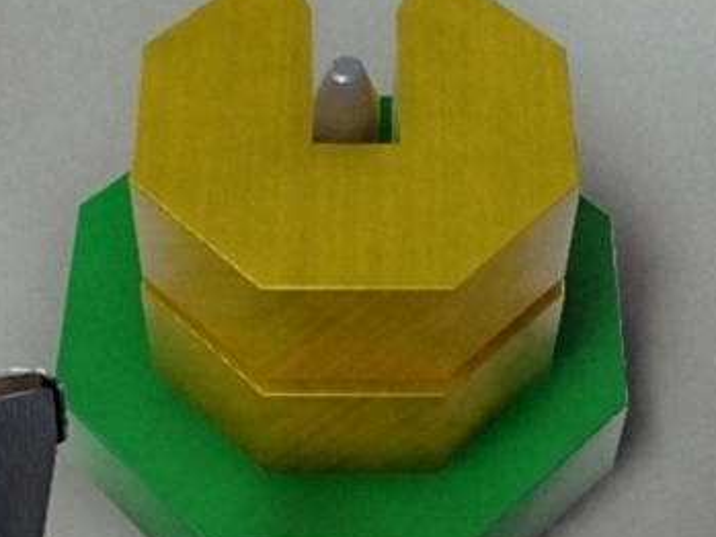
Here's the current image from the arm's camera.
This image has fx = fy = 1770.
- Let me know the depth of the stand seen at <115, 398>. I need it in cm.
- 15.9cm
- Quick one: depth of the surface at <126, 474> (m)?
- 0.157m
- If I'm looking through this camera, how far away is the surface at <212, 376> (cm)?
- 15.0cm
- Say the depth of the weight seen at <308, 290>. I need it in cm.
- 13.5cm
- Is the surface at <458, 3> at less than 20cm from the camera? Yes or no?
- Yes
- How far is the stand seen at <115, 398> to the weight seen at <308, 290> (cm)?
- 3.2cm
